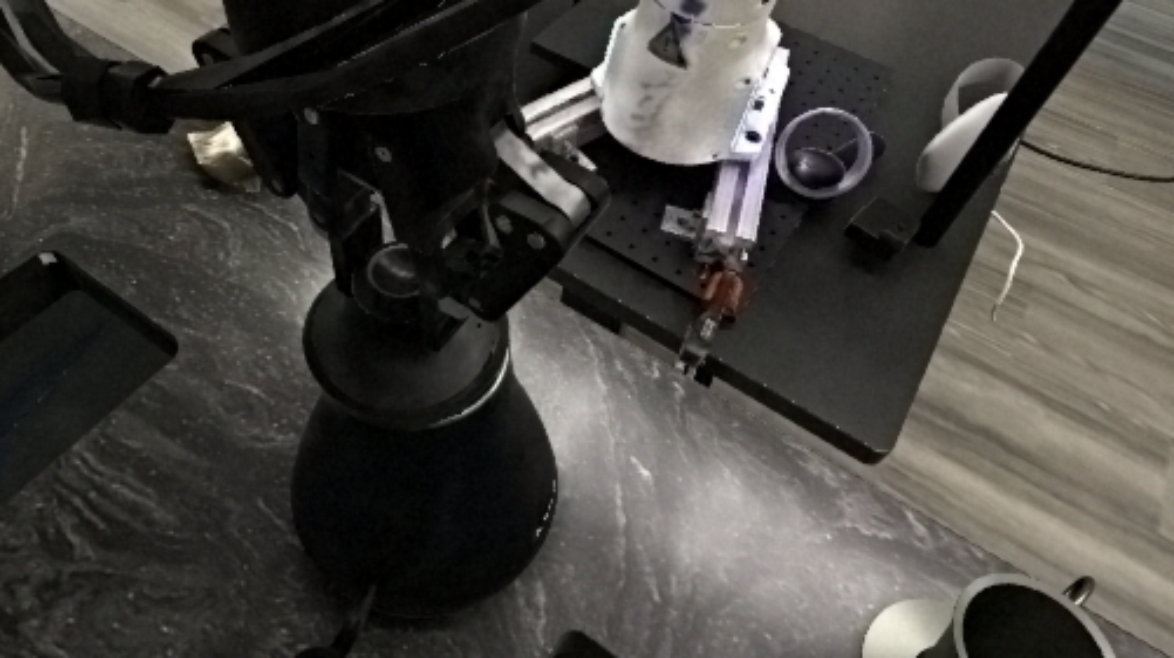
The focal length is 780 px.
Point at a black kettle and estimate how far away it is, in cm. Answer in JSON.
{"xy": [373, 488], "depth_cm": 35.2}
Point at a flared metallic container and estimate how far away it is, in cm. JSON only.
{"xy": [1006, 654], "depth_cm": 39.3}
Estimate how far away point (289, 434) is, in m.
0.479
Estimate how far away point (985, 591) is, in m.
0.369
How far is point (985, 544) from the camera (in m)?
1.353
